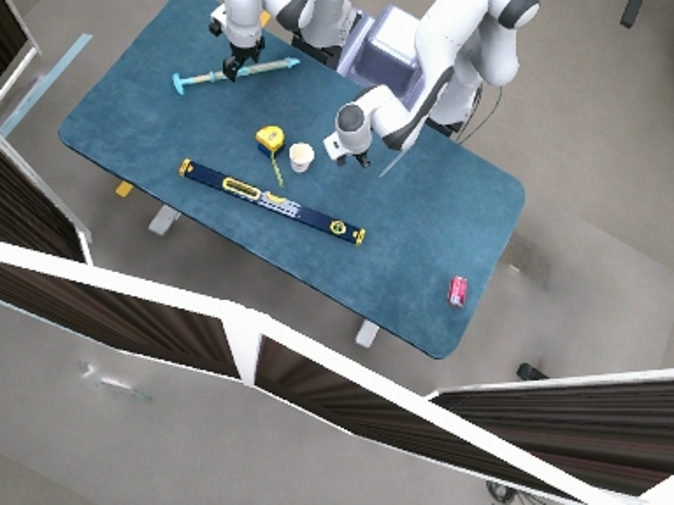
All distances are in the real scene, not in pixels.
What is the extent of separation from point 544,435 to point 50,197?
163.7 cm

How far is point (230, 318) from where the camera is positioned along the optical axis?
0.53 metres

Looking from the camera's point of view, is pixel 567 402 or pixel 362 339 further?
pixel 362 339

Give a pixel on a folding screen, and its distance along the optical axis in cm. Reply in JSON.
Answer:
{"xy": [634, 439], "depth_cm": 76.5}

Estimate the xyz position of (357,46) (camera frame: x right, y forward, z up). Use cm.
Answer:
(8.8, 227.4, 88.4)

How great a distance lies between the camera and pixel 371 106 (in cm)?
132.4

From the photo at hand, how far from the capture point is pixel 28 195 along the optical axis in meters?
1.57

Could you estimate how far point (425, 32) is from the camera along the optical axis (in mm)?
1193

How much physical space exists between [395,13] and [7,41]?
62.09 inches

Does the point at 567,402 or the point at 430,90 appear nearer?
the point at 567,402

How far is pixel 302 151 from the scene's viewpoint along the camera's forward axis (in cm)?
166.7

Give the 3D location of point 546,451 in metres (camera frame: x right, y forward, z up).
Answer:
(0.356, 0.886, -0.337)

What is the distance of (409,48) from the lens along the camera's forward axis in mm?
1848

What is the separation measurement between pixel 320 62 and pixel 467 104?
537mm

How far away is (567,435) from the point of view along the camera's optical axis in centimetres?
91.5

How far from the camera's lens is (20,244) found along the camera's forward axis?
1332mm

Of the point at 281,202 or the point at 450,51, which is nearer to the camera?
the point at 450,51

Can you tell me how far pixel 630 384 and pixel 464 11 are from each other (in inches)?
33.81
